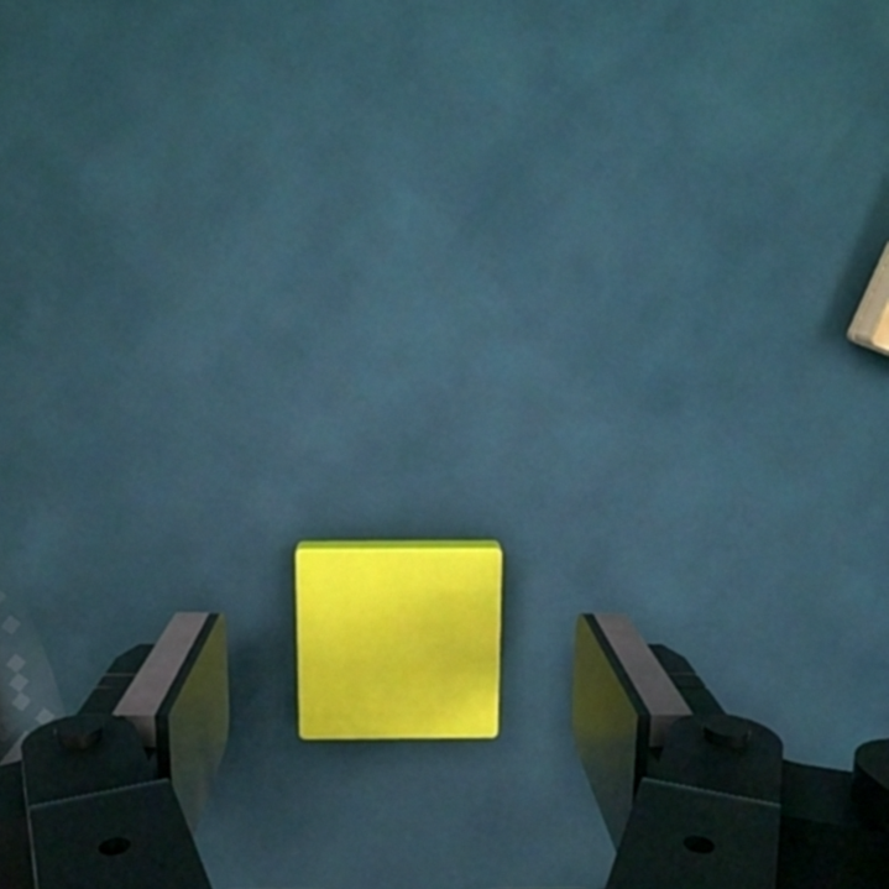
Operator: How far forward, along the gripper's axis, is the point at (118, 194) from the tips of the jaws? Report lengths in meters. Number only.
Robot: 0.027
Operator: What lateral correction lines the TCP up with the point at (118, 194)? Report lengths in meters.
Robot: 0.045 left
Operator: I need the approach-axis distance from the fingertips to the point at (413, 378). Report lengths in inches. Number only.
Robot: 1.1
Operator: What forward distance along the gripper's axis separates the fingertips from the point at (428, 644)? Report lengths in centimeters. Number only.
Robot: 2.2
